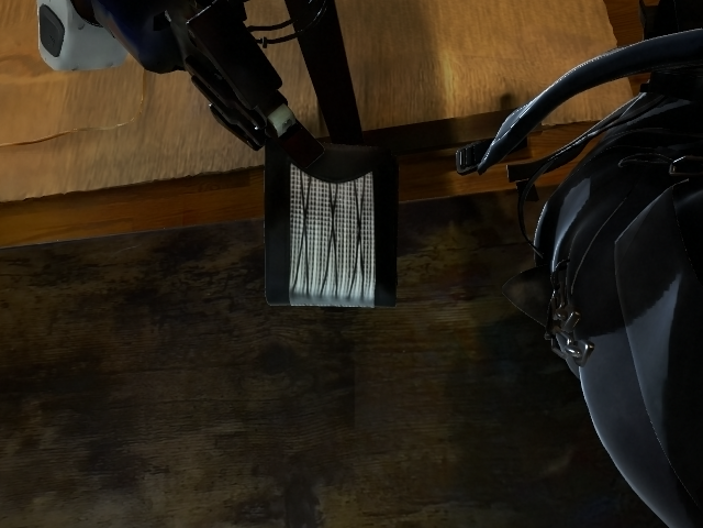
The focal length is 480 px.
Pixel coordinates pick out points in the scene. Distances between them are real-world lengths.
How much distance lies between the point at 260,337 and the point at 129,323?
122 millimetres

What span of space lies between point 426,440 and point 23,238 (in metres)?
1.41

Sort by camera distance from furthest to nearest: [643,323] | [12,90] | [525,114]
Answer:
1. [12,90]
2. [525,114]
3. [643,323]

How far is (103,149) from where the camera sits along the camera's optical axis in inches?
55.13

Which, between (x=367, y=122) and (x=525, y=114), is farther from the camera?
(x=367, y=122)

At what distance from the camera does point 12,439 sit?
0.40 m

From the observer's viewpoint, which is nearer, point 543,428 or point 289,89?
point 543,428

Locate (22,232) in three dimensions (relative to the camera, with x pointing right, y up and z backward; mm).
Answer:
(-938, 89, -1360)

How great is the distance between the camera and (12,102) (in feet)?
4.89

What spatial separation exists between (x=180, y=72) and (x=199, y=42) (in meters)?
1.33

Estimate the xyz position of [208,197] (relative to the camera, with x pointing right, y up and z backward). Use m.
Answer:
(-0.399, 0.185, -1.326)

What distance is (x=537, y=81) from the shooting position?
4.281 feet

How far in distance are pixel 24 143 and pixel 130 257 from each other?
51.02 inches

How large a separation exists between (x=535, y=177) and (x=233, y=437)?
296mm

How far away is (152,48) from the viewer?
0.32 metres

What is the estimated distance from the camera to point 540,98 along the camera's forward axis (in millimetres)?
311

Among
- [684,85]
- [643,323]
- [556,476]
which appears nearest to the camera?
[643,323]

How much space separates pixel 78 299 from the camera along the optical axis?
1.428ft

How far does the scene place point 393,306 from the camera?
32.6cm

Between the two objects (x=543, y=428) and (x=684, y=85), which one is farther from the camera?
(x=543, y=428)

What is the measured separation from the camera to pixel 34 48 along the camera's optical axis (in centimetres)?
154.8

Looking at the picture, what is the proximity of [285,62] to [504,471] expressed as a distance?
4.407 ft

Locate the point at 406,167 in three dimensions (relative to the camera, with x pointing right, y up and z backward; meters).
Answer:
(0.149, 0.259, -1.285)
